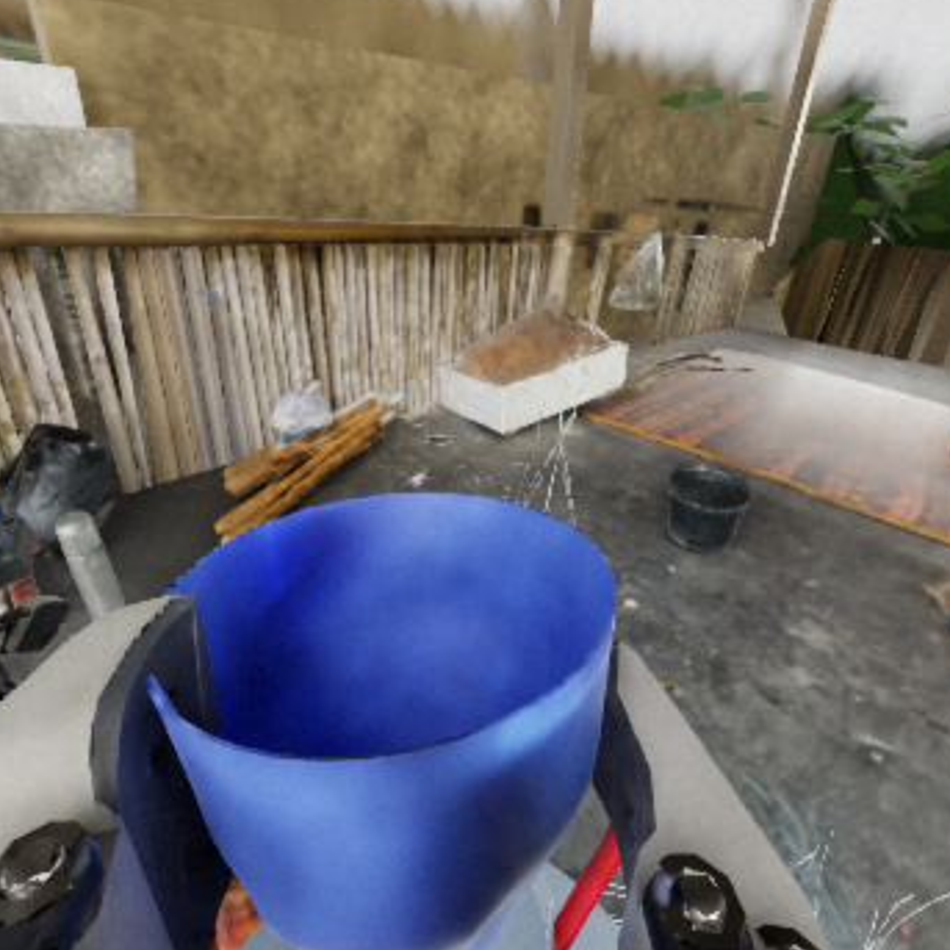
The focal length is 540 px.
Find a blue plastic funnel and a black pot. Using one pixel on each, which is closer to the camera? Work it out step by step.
Blue plastic funnel: pixel (391, 682), depth ≈ 12.9 cm
Black pot: pixel (713, 494), depth ≈ 107.2 cm
Comparison: 12.9 < 107.2
Answer: blue plastic funnel
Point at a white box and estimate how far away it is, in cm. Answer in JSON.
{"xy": [508, 400], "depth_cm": 142.0}
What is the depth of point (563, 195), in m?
1.658
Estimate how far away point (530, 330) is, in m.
1.560
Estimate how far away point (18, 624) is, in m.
0.506
